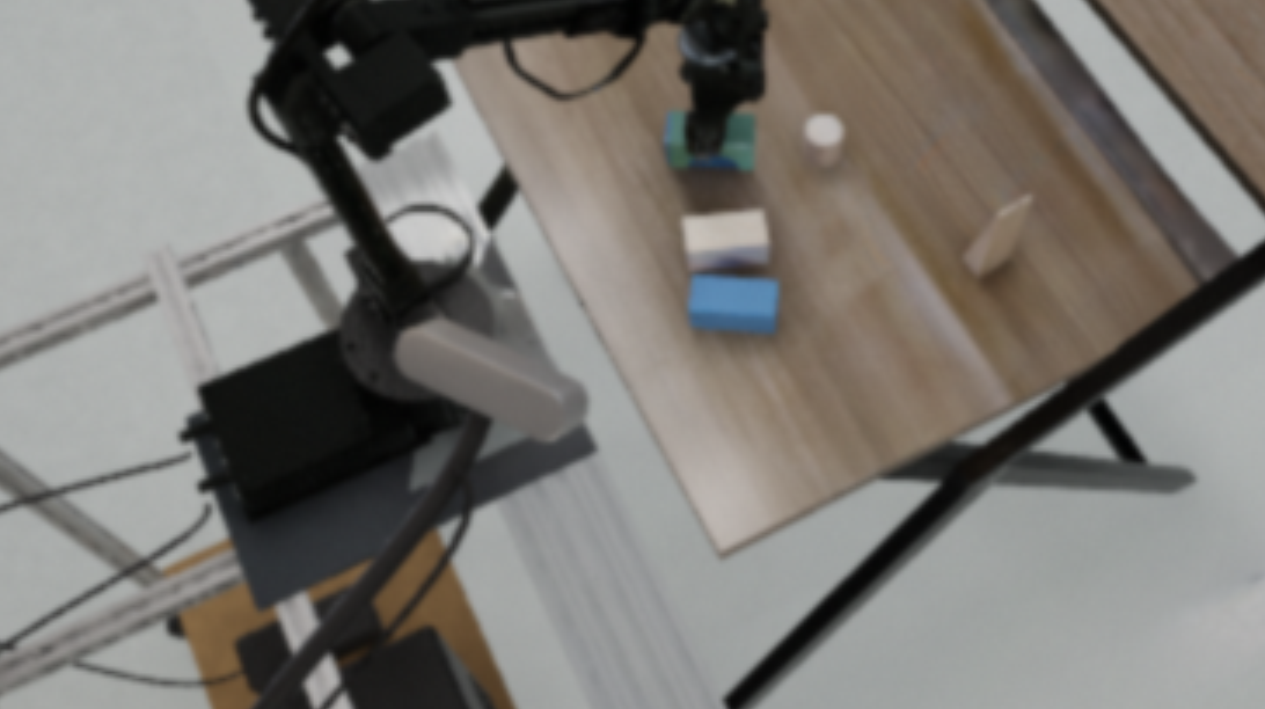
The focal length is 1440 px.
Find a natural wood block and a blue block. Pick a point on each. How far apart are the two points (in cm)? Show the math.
Natural wood block: at (710, 241), depth ≈ 104.2 cm
Blue block: at (755, 311), depth ≈ 101.8 cm
Difference in the image plane ≈ 6.0 cm
Depth difference = 104.2 - 101.8 = 2.4 cm
Straight-line distance = √(difference in the image plane² + depth difference²) = √(6.0² + 2.4²) = 6.5 cm
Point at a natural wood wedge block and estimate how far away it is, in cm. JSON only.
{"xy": [992, 238], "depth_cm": 100.6}
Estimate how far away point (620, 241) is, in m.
1.077
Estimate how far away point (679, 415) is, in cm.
101.6
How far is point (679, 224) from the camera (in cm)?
108.3
